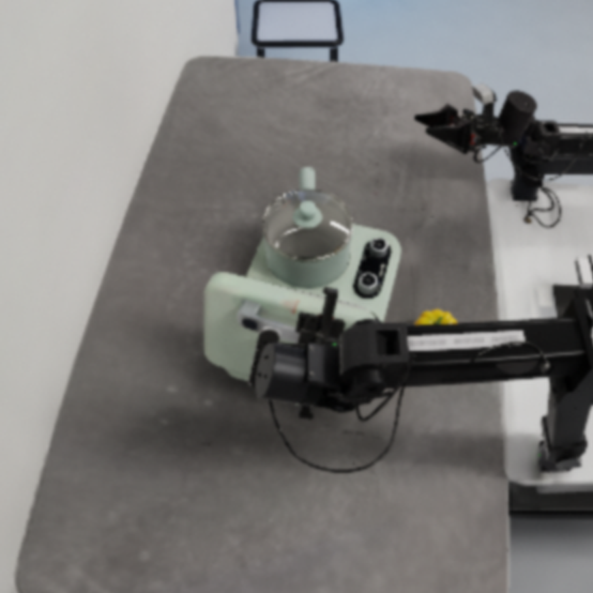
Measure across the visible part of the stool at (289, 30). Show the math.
Physical span ≈ 34.2 cm
Endpoints: (251, 30), (342, 30)
Span in the image = 342 − 251 = 91 px
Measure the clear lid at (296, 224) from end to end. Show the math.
Physical span ≈ 15.6 cm
Endpoints: (263, 224), (352, 224)
Span in the image = 352 − 263 = 89 px
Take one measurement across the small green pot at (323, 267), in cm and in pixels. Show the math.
Physical span ≈ 14.2 cm
Endpoints: (268, 264), (348, 257)
Span in the image = √((348 − 268)² + (264 − 257)²) = 80 px
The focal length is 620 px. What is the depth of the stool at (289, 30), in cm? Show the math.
Depth = focal length × physical span / span in the image = 620 × 34.2 / 91 = 233.0 cm
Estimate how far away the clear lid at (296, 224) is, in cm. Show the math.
Depth = focal length × physical span / span in the image = 620 × 15.6 / 89 = 108.7 cm
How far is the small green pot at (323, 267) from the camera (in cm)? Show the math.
Depth = focal length × physical span / span in the image = 620 × 14.2 / 80 = 110.0 cm
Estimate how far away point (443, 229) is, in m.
1.258
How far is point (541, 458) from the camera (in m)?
0.915
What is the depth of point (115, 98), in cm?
118.6
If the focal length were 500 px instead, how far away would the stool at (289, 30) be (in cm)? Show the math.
Depth = focal length × physical span / span in the image = 500 × 34.2 / 91 = 187.9 cm
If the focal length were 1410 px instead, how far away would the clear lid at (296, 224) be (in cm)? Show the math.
Depth = focal length × physical span / span in the image = 1410 × 15.6 / 89 = 247.1 cm
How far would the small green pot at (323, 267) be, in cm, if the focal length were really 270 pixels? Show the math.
Depth = focal length × physical span / span in the image = 270 × 14.2 / 80 = 47.9 cm
